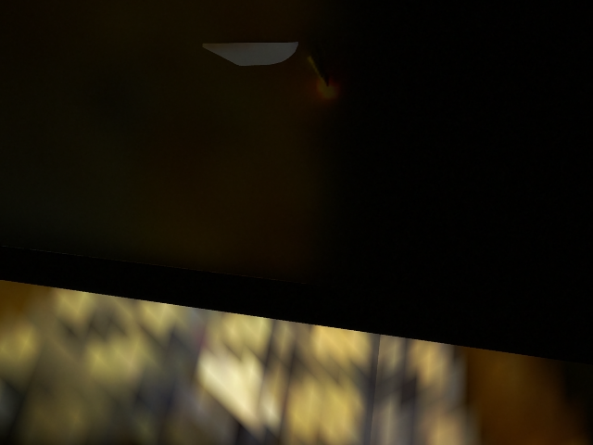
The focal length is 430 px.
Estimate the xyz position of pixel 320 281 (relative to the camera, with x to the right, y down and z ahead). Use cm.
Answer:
(4.7, 11.7, 85.1)

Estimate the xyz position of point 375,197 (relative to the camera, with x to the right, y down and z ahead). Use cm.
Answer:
(14.2, -4.6, 76.8)

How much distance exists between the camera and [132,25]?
30.00 inches

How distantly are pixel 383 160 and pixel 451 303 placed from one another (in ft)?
0.982

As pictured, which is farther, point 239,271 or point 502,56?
point 239,271

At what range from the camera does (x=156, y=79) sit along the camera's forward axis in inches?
30.95

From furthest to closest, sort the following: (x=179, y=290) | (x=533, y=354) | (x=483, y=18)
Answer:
1. (x=179, y=290)
2. (x=533, y=354)
3. (x=483, y=18)

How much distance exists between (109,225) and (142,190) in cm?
12.3

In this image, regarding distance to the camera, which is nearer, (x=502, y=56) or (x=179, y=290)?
(x=502, y=56)

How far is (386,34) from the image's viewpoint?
26.58 inches

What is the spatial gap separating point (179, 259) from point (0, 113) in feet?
1.553

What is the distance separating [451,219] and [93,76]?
2.336ft

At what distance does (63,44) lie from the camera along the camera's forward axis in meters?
0.804

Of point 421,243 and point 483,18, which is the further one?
point 421,243

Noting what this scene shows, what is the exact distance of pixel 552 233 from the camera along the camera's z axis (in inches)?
28.35

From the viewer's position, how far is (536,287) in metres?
0.757

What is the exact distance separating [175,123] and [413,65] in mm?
436

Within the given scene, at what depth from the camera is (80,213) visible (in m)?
0.928

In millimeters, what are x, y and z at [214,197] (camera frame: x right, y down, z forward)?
(-161, -50, 841)

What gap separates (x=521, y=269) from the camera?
29.63 inches

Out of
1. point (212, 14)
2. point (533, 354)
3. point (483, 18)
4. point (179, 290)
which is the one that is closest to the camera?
point (483, 18)

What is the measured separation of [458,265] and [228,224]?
44.1cm

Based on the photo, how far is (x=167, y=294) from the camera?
0.946 meters
